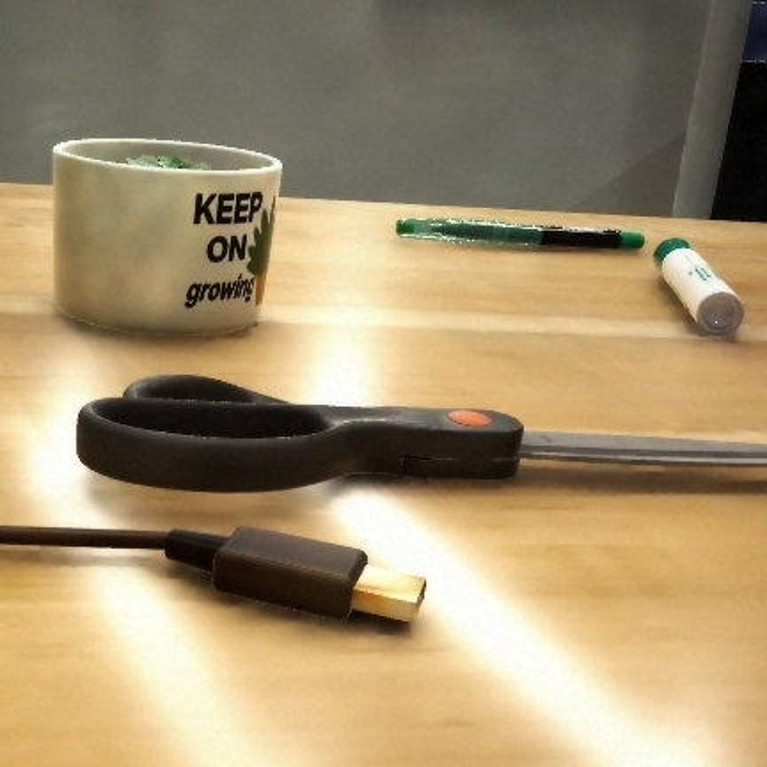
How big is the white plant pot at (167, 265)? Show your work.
Real size ≈ 7.5 cm
Opposite edges: (53, 231), (271, 243)
Apparent size = √((271 - 53)² + (243 - 231)²) = 218 px
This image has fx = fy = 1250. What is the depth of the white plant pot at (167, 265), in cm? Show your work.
Distance = focal length · real size / apparent size = 1250 · 7.5 / 218 = 43.0 cm
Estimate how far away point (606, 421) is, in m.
0.37
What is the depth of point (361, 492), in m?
0.30
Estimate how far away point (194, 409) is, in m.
0.30
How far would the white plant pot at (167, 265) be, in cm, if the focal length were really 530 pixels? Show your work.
Distance = focal length · real size / apparent size = 530 · 7.5 / 218 = 18.2 cm
